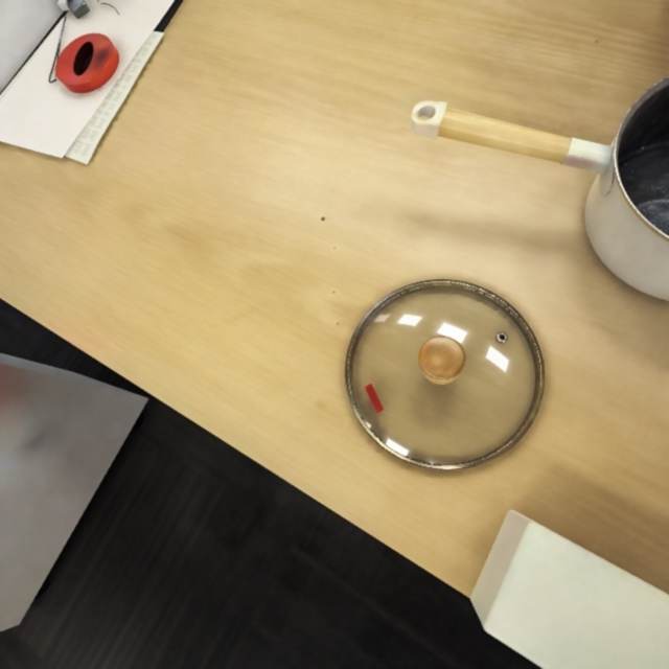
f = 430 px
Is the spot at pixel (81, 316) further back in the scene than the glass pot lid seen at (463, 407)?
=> yep
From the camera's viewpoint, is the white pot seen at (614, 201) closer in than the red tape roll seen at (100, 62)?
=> yep
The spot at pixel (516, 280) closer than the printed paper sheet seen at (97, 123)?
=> yep
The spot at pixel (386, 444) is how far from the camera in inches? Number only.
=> 14.3
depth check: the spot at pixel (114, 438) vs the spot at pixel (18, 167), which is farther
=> spot at pixel (114, 438)
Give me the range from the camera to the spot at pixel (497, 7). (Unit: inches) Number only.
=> 19.0
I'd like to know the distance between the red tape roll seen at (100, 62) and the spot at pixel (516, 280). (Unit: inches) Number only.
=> 23.2
